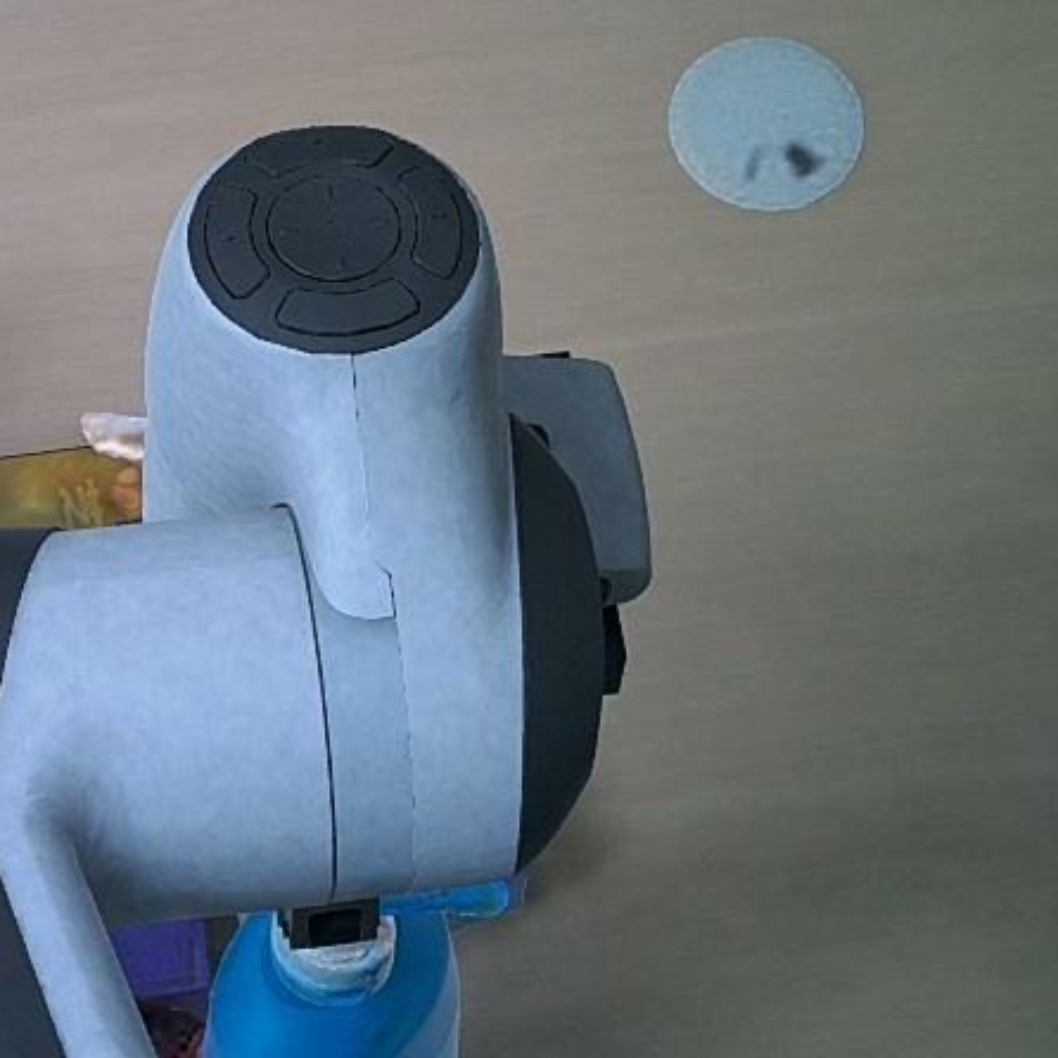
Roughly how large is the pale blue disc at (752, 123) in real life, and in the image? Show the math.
Actual size ≈ 7.2 cm
Edge pixels: (668, 123), (865, 123)
Size in pixels = 865 - 668 = 197 px
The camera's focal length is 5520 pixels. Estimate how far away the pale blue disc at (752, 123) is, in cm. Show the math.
Distance from the camera = focal length · actual size / size in pixels = 5520 · 7.2 / 197 = 201.7 cm
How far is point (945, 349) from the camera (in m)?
1.99
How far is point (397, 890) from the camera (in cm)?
132.1
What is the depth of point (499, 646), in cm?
128.9
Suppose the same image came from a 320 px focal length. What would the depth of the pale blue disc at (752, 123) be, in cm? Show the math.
Distance from the camera = focal length · actual size / size in pixels = 320 · 7.2 / 197 = 11.7 cm
